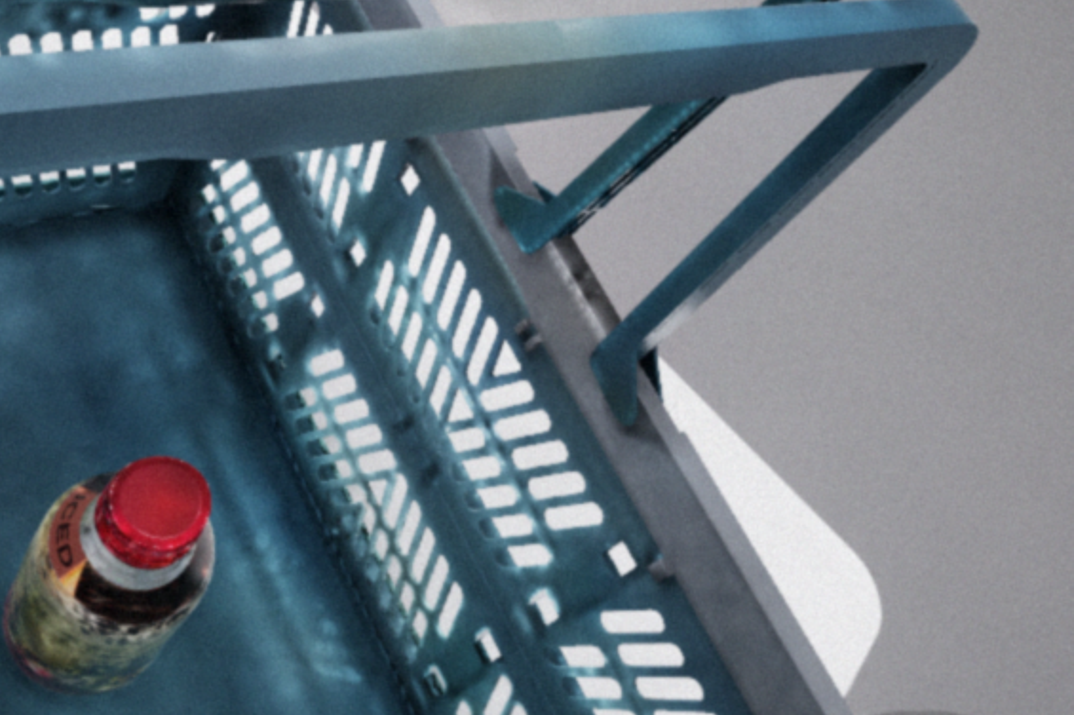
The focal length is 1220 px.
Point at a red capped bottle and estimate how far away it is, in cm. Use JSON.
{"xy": [67, 592], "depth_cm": 43.2}
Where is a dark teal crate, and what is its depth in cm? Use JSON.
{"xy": [56, 326], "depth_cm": 58.8}
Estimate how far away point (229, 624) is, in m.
0.550
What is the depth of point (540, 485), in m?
0.680
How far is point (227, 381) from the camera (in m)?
0.616
